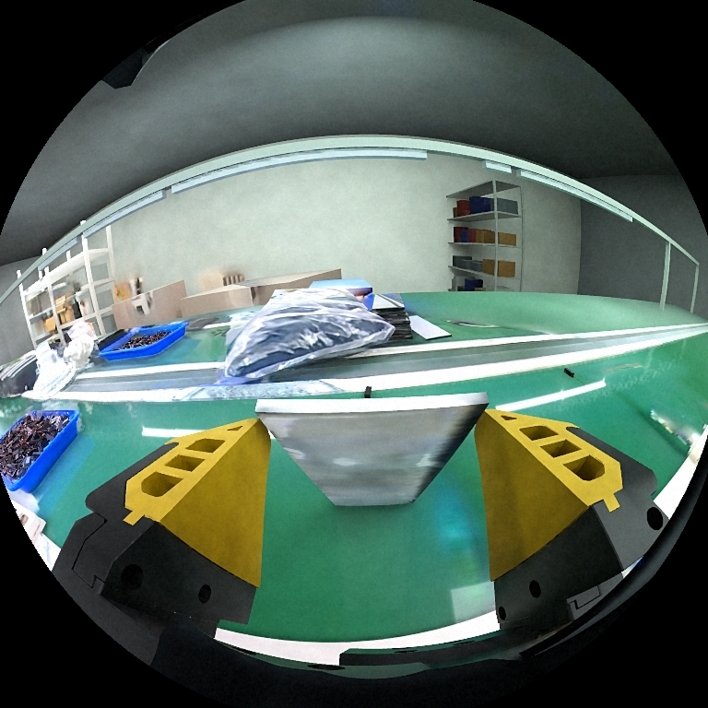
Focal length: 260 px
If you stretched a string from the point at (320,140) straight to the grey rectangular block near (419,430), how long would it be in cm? 94.9
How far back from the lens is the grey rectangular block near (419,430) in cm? 9.0
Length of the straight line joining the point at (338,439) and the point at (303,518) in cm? 18.2
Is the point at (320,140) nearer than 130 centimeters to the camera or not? yes
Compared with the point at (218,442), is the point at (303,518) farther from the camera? yes
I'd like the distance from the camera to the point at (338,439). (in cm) 9.5
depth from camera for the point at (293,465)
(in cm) 28.4
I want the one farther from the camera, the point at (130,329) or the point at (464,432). point at (130,329)
